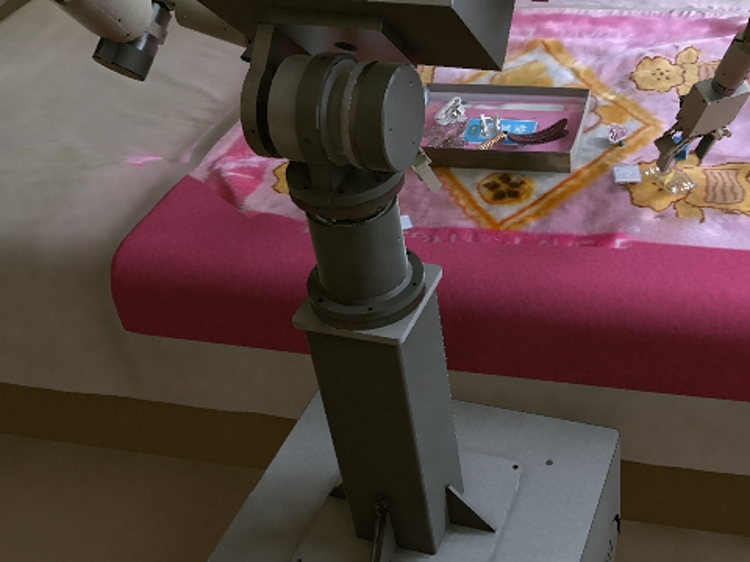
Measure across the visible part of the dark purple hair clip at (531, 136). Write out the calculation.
True size ≈ 9.3 cm
Opposite edges: (512, 142), (563, 128)
Size in the image = √((563 − 512)² + (142 − 128)²) = 53 px
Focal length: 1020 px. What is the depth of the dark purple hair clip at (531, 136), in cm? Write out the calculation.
Distance from the camera = focal length × true size / size in the image = 1020 × 9.3 / 53 = 179.0 cm
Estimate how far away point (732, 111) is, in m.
1.51
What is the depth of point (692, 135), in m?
1.52
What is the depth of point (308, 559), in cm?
137.9
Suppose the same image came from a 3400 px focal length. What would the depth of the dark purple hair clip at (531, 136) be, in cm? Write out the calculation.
Distance from the camera = focal length × true size / size in the image = 3400 × 9.3 / 53 = 596.6 cm
